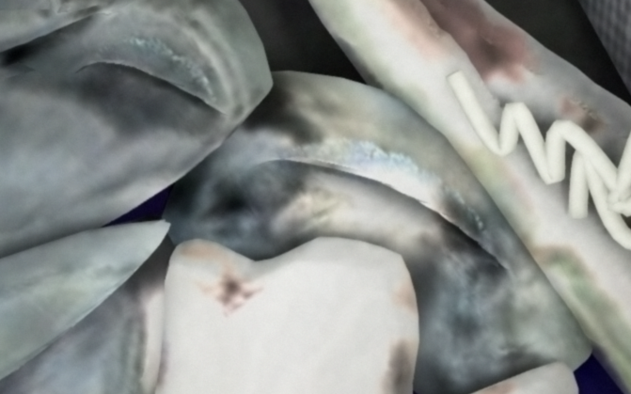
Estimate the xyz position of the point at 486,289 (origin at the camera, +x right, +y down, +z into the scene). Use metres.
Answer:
(0.041, 0.022, 0.444)

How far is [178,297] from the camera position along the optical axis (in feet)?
1.33

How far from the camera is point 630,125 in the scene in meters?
0.47

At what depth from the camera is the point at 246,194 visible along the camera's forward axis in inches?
16.65

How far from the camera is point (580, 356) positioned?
1.476ft

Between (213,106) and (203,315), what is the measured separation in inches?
1.82

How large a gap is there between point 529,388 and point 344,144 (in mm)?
71

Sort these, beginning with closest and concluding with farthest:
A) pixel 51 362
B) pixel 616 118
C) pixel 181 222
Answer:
pixel 51 362, pixel 181 222, pixel 616 118

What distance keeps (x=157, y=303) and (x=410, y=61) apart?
0.09m

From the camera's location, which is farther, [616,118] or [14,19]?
[616,118]

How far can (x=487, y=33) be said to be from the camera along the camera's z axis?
46.4 centimetres

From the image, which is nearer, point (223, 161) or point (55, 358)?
point (55, 358)

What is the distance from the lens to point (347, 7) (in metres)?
0.45

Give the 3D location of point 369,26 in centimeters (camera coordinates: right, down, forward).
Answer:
(1.3, -4.1, 44.9)

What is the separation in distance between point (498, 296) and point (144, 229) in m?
0.10

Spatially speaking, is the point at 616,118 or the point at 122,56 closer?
the point at 122,56

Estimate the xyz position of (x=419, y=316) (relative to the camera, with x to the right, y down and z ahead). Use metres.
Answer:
(0.025, 0.028, 0.437)

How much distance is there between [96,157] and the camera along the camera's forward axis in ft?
1.31

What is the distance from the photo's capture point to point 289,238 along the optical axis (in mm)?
427

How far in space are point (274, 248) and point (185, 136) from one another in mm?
37

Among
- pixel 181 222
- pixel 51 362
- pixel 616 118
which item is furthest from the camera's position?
pixel 616 118

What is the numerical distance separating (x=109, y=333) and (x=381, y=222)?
77mm

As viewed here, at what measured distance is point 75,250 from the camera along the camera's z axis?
14.92 inches
